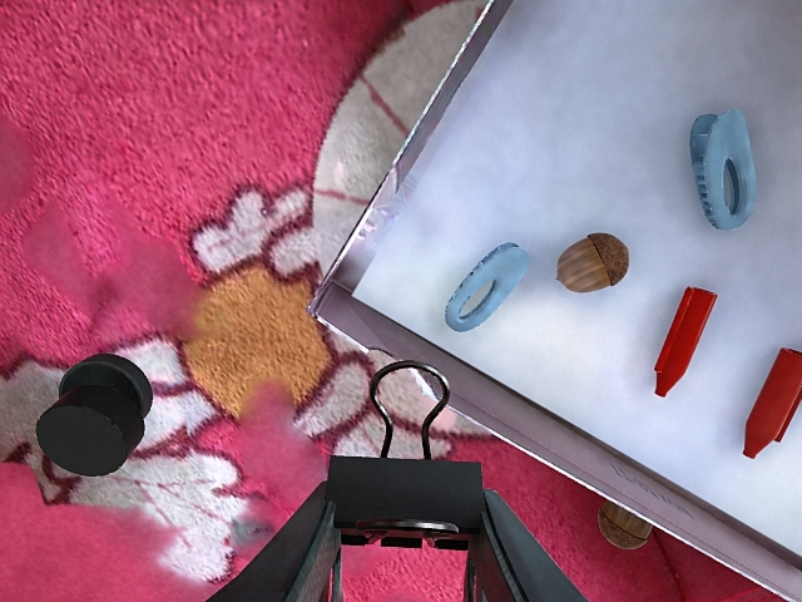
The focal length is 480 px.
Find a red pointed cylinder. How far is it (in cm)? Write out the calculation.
Location: (697, 306)
Endpoints: (660, 396), (702, 289)
Apparent size = sqrt((702 - 660)^2 + (396 - 289)^2) = 115 px
True size: about 4.0 cm
Distance = focal length * true size / apparent size = 480 * 4.0 / 115 = 16.7 cm
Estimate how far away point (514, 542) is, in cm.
7.5
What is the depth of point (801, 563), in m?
0.199
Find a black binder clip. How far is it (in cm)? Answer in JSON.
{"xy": [456, 503], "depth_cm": 8.7}
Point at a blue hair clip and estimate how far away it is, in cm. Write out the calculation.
Location: (511, 261)
Endpoints: (450, 328), (521, 248)
Apparent size = sqrt((521 - 450)^2 + (328 - 248)^2) = 107 px
True size: about 3.7 cm
Distance = focal length * true size / apparent size = 480 * 3.7 / 107 = 16.6 cm
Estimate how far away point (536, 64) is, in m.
0.152
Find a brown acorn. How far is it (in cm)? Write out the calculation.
Location: (593, 266)
Endpoints: (584, 238), (600, 289)
Apparent size = sqrt((600 - 584)^2 + (289 - 238)^2) = 53 px
True size: about 1.7 cm
Distance = focal length * true size / apparent size = 480 * 1.7 / 53 = 15.4 cm
